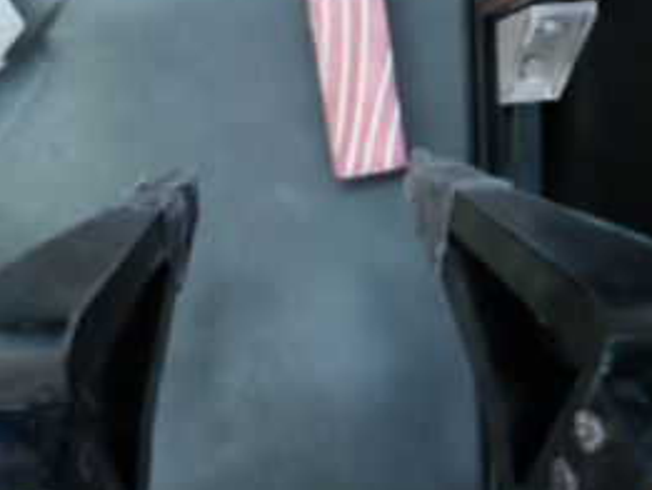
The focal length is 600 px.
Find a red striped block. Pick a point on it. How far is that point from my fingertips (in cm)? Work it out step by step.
Where the fingertips would meet: pixel (300, 171), depth ≈ 14.8 cm
Red striped block: pixel (358, 16), depth ≈ 21.0 cm
Forward = object depth − fingertip depth = 21.0 − 14.8 = 6.2 cm
Right of the fingertips ≈ 2.3 cm
Down from the fingertips ≈ -5.9 cm
Total distance = √(forward² + right² + down²) = √(6.2² + 2.3² + (-5.9)²) = 8.9 cm
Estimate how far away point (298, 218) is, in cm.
23.2
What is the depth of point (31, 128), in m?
0.23
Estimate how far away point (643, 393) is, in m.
0.07
